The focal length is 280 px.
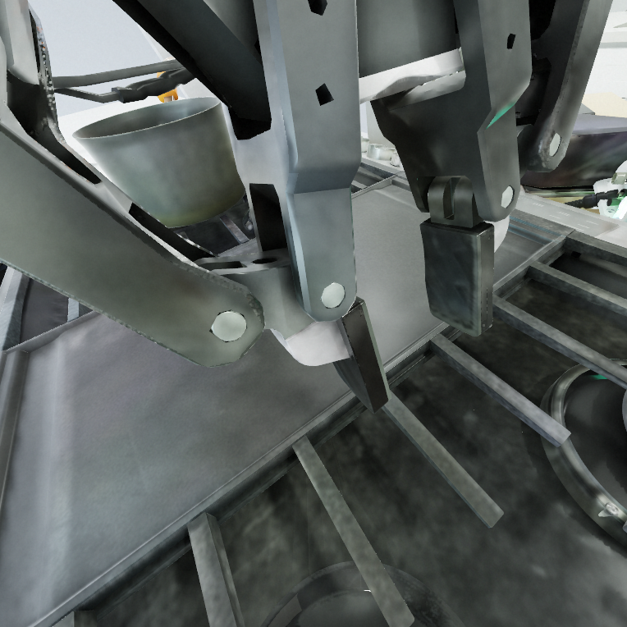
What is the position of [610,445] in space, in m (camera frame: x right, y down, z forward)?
(0.191, 0.083, 0.158)

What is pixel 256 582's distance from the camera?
0.17 metres

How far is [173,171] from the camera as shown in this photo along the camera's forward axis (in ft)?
1.09

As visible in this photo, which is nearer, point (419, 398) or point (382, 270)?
point (419, 398)

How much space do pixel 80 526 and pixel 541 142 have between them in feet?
0.85

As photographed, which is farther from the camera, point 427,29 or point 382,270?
point 382,270

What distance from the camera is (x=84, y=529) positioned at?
17.0 centimetres

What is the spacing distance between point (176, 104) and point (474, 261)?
498 millimetres

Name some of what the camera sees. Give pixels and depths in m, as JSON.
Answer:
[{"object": "metal grate", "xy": [214, 570], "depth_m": 0.138}]

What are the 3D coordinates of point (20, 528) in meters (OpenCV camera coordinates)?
(-0.158, 0.118, 0.182)

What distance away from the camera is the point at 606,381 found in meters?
0.18

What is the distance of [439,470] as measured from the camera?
0.466ft

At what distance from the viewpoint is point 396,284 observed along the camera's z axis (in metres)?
0.24

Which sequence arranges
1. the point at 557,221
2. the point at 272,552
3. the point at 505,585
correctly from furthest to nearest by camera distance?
the point at 557,221 → the point at 272,552 → the point at 505,585

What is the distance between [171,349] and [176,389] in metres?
0.20

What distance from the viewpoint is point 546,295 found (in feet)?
0.82

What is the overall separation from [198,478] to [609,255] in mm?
348

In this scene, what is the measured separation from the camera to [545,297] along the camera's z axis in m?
0.25
